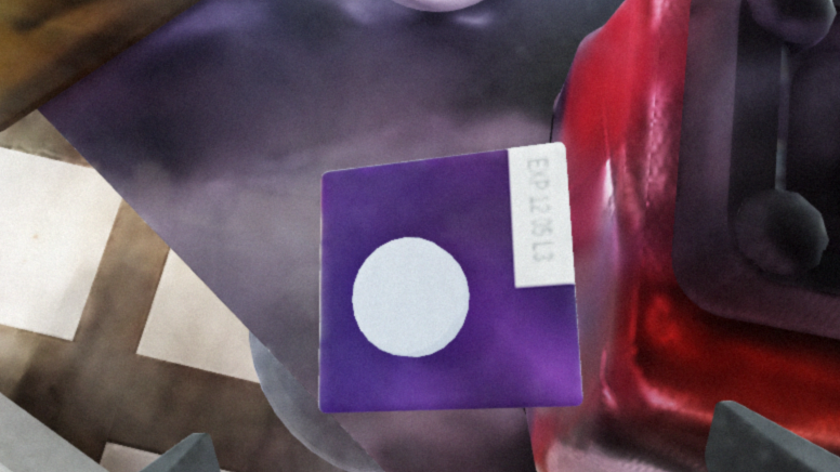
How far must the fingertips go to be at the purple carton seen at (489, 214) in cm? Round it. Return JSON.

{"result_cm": 8}

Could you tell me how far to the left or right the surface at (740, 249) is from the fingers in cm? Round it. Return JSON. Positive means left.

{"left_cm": -9}

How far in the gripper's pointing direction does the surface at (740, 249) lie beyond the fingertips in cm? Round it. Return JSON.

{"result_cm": 9}

